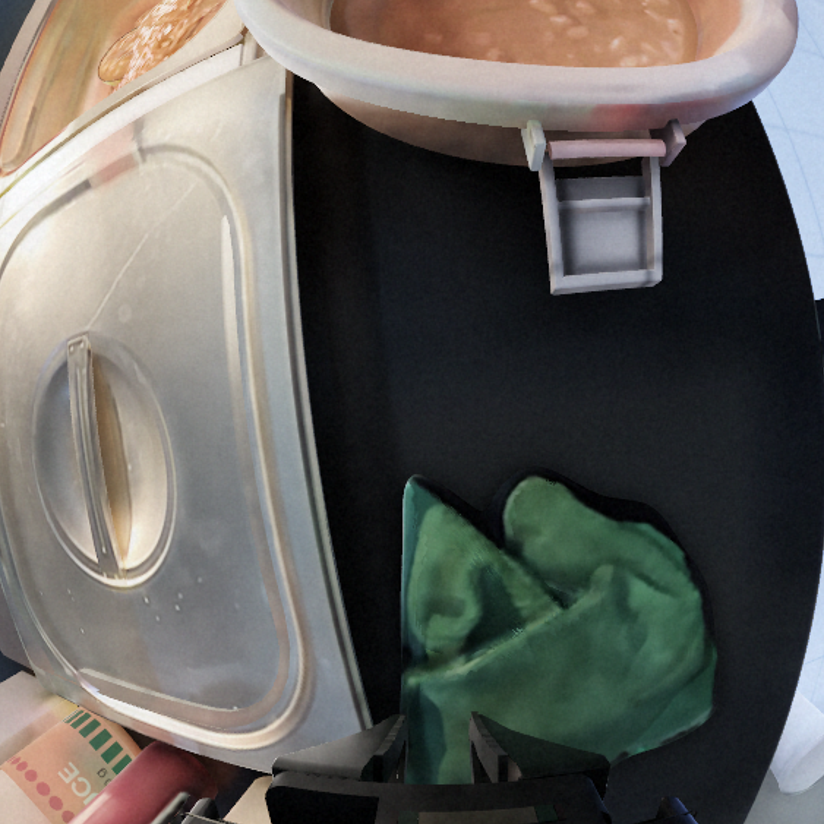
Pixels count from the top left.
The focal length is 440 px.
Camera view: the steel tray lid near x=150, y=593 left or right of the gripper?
left

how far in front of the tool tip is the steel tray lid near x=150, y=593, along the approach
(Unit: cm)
2.7 centimeters

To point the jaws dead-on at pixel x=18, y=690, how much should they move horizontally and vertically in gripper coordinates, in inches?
13.4 inches to the left, 3.8 inches down

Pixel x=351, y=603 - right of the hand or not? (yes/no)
no

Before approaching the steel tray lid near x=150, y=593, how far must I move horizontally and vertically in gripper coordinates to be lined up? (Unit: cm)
13.9 centimeters to the left, 3.6 centimeters up

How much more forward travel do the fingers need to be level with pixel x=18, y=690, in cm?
6.1 centimeters

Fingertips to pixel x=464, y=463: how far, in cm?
10.4 centimeters

